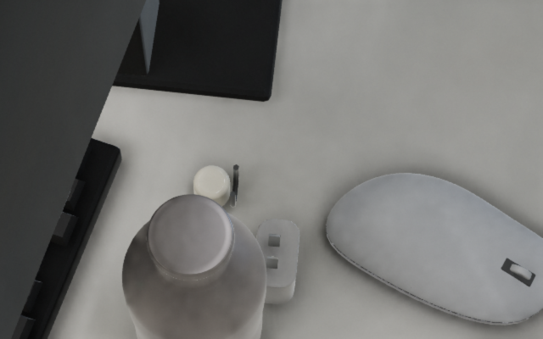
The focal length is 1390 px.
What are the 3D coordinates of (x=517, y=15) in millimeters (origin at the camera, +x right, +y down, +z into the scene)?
(144, -90, 814)

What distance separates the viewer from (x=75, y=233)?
0.740m

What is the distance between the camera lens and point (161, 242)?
59.8 cm

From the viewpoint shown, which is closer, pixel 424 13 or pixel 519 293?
pixel 519 293

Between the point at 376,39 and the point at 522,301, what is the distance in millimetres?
178

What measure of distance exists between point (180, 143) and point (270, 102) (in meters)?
0.057

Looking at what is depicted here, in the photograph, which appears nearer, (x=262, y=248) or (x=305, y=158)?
(x=262, y=248)

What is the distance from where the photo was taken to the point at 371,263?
0.738 m

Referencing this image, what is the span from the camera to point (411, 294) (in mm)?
739

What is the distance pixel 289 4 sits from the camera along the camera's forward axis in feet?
2.667

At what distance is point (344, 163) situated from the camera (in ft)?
2.548

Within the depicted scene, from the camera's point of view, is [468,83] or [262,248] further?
[468,83]

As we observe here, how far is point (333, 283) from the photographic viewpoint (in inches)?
29.56

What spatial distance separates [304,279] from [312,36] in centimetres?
14.7

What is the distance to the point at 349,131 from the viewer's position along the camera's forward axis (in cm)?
78.4

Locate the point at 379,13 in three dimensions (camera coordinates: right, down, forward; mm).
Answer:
(63, -91, 812)

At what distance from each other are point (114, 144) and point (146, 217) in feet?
0.155

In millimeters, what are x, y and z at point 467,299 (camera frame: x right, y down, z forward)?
(103, 69, 731)

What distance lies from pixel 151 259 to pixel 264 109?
18.8 cm

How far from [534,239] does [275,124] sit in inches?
6.20

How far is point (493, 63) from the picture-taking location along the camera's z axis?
0.802 meters
